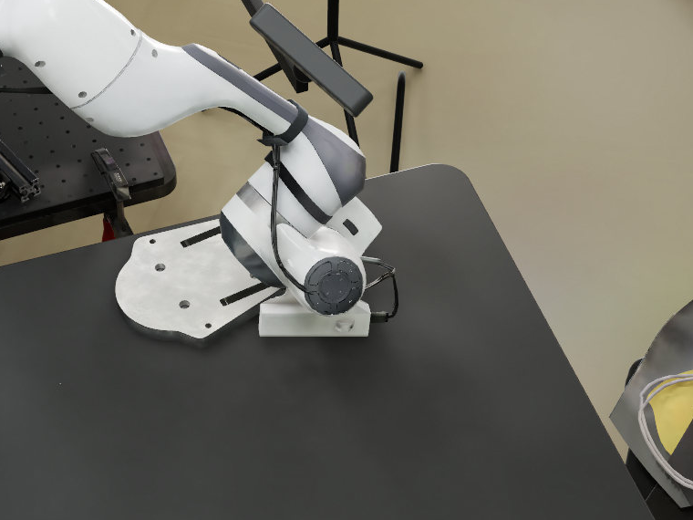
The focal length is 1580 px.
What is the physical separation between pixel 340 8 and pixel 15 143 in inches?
57.65

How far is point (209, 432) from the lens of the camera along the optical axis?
1.88 m

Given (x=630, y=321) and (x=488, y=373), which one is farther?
(x=630, y=321)

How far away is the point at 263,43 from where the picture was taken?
3.44 meters

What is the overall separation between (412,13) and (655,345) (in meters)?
1.48

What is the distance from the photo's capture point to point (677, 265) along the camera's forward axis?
3040 mm

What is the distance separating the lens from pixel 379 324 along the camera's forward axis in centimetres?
199.1

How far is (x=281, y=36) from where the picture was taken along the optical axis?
74.28 inches

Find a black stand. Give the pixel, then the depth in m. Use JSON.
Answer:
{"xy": [331, 8], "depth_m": 2.996}

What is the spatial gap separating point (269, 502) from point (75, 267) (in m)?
0.44

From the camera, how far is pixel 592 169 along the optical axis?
3.21 m

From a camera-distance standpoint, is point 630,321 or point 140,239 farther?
point 630,321

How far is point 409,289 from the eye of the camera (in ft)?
6.66

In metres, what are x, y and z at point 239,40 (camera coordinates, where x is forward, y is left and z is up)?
(3.442, 0.234, 0.479)

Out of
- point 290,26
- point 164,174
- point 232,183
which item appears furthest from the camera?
point 232,183

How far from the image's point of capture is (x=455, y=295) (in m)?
2.02

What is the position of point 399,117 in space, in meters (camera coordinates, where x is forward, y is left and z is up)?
(3.266, -0.111, 0.296)

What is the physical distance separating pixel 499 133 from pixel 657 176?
33.6 centimetres
